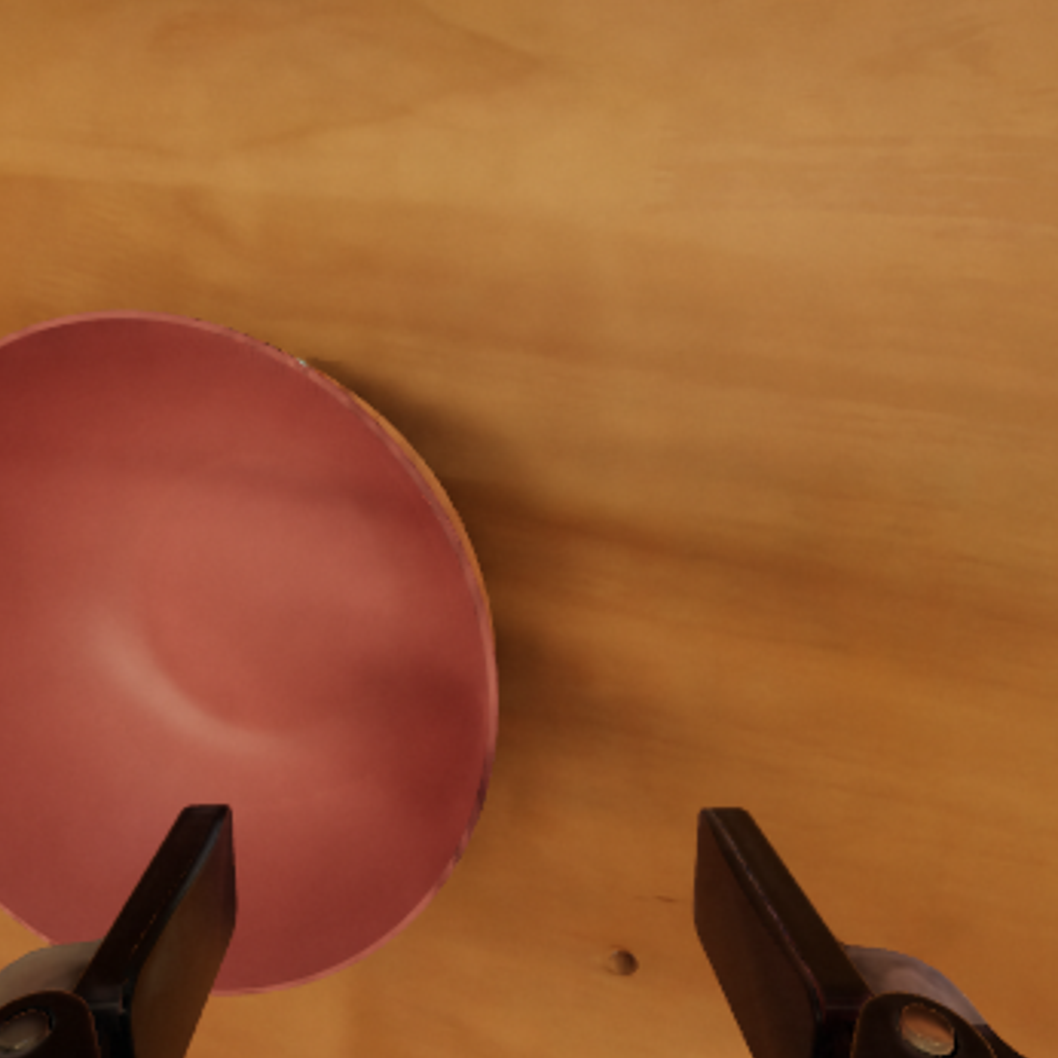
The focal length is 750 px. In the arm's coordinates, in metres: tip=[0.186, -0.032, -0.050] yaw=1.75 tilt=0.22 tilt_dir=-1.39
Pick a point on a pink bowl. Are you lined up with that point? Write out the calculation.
Pink bowl: at (252, 591)
Going straight down, the gripper lands at: (496, 730)
Offset right in the picture: about -0.088 m
Offset up in the picture: about 0.007 m
Picture right, in the arm's axes = (cos(yaw), sin(yaw)) = (cos(1.75), sin(1.75)) = (-0.178, 0.984)
Picture up, in the arm's axes = (-sin(yaw), cos(yaw)) = (-0.984, -0.178)
Move = offset right * picture right + offset up * picture up = -0.088 * (-0.178, 0.984) + 0.007 * (-0.984, -0.178) = (0.009, -0.088) m
New position = tip + move = (0.186, -0.032) + (0.009, -0.088) = (0.195, -0.120) m
Length of the move = sqrt(0.009^2 + (-0.088)^2) = 0.088 m
Lined up (within 0.02 m)? 0.088 >= 0.02, so no
